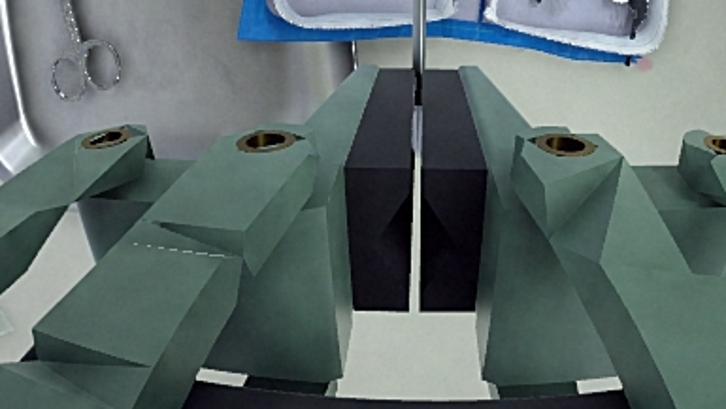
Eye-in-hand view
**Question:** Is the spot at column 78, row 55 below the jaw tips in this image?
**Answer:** no

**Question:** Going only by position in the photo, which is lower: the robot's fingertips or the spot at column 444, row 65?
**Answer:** the robot's fingertips

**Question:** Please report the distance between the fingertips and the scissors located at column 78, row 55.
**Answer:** approx 186mm

